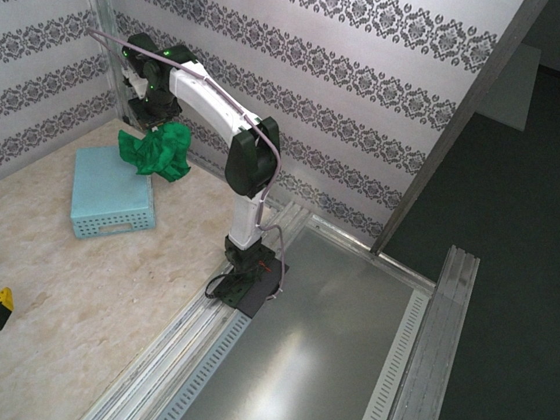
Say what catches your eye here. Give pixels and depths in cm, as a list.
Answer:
- light blue plastic basket (102, 183): 96.7 cm

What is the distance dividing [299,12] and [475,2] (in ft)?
1.11

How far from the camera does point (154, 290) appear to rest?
0.88 metres

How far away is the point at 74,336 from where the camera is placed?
785 mm

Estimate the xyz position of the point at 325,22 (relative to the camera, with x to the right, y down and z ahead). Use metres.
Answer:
(0.095, -0.395, 0.723)

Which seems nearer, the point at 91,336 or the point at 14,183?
the point at 91,336

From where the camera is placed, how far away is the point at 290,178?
1082 millimetres

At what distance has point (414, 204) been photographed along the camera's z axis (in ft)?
7.64

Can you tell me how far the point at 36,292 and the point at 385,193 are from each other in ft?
2.97

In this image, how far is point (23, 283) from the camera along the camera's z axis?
0.84 metres

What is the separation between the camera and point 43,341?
769 millimetres

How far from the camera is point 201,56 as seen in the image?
96.8 centimetres

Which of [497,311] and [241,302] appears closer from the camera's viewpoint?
[241,302]

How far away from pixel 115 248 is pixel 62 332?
235 mm

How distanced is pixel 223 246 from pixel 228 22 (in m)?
0.59

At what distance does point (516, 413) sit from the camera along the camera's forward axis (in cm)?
156.6

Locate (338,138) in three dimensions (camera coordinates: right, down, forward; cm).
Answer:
(15.1, -18.4, 89.1)

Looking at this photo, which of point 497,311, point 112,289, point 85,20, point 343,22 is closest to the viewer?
point 343,22
